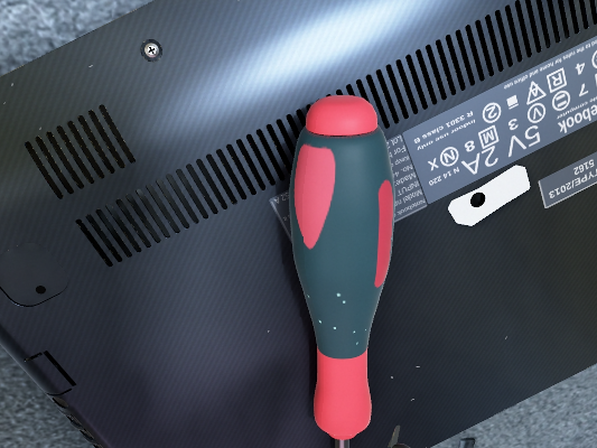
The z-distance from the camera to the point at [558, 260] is 17.5 cm.
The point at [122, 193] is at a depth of 14.1 cm.
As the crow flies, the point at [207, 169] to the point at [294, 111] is 2.9 cm.
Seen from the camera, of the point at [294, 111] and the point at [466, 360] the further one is the point at [466, 360].
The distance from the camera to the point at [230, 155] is 14.2 cm.
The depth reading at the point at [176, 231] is 15.0 cm.
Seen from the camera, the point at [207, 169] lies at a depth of 14.2 cm.
